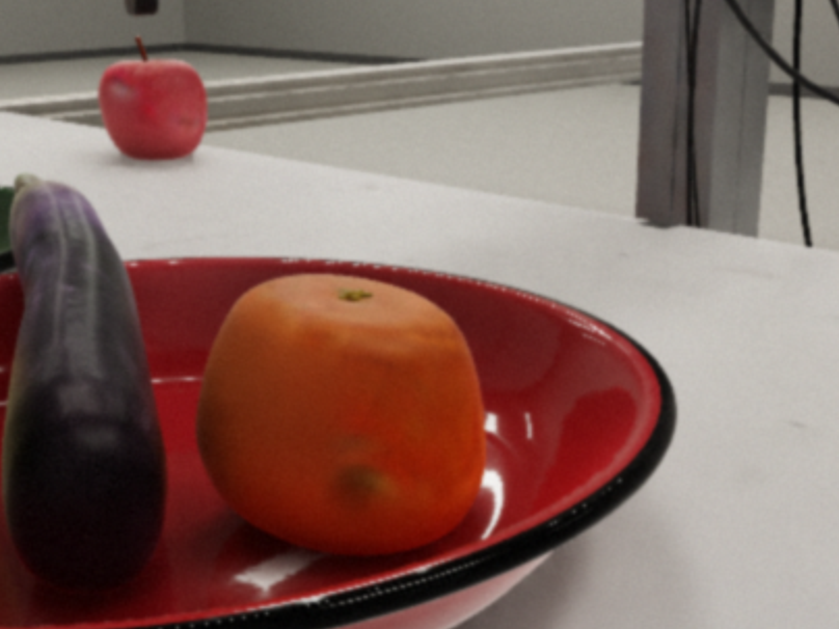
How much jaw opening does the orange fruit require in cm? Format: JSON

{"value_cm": 6.2}

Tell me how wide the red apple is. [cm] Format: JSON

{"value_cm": 7.5}

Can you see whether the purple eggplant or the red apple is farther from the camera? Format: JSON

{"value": "red apple"}

